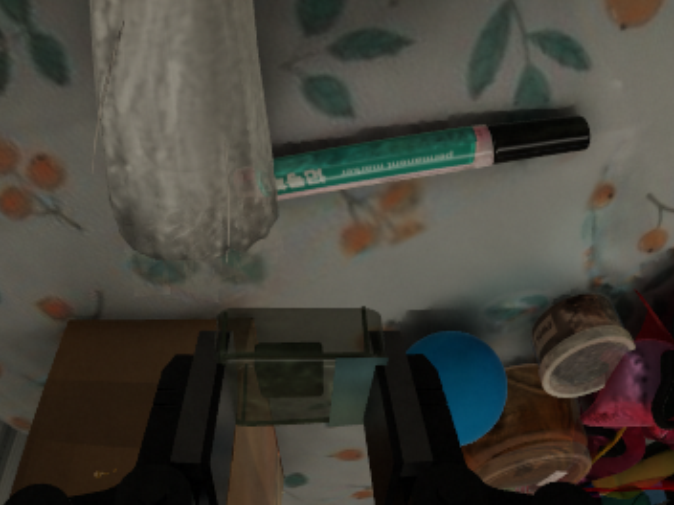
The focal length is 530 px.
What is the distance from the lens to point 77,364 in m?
0.25

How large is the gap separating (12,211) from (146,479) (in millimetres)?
203

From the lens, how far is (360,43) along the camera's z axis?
0.18m

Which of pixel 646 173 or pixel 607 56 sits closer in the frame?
pixel 607 56

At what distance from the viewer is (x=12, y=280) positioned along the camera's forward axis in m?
0.25

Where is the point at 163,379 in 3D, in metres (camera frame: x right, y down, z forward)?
(-0.034, 0.025, 0.099)

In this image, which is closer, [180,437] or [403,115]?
[180,437]

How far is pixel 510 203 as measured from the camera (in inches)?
9.21

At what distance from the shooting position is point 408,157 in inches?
7.73

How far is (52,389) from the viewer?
241mm

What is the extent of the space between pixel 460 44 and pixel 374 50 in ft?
0.11

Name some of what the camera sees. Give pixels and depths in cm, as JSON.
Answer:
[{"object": "small translucent block", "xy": [257, 349], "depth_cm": 9.8}]

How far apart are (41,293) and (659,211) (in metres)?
0.33

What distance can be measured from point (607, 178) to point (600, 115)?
0.04 m

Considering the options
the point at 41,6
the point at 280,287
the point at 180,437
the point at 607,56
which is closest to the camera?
the point at 180,437

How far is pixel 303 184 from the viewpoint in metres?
0.20

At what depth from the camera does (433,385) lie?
102mm

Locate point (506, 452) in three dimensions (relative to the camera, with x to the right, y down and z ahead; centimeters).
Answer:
(10.0, 11.5, 28.4)
